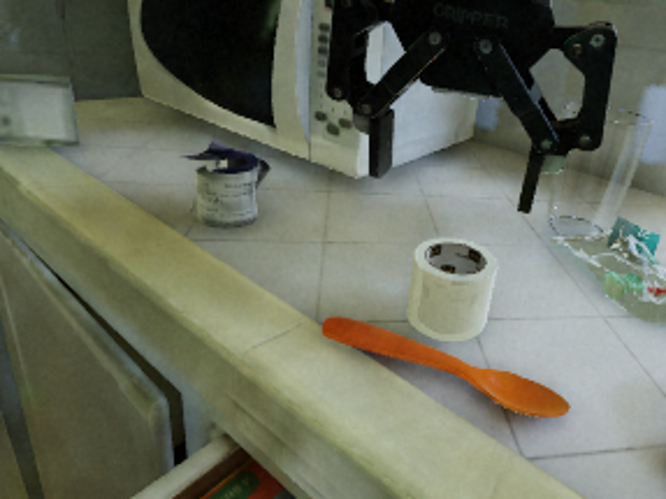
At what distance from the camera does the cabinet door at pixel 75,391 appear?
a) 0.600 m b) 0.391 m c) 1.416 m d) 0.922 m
a)
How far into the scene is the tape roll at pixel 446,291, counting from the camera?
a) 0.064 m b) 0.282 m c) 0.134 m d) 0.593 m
b)
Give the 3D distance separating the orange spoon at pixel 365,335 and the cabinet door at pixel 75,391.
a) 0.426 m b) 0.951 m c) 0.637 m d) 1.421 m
a)
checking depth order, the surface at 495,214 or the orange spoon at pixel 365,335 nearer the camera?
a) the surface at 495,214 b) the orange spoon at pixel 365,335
b)
